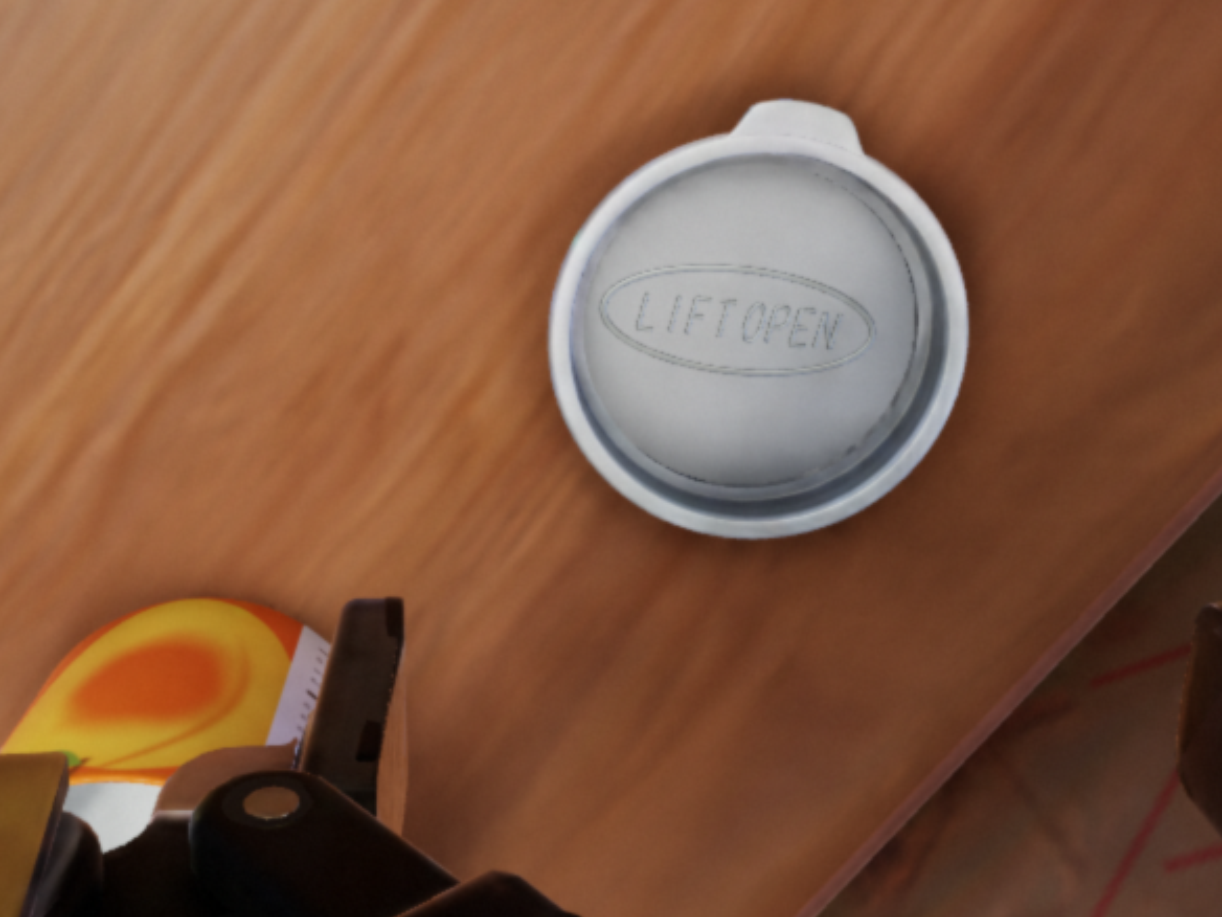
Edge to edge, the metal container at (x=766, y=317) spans 2.6 inches.
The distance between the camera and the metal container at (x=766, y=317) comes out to 9.1 inches.
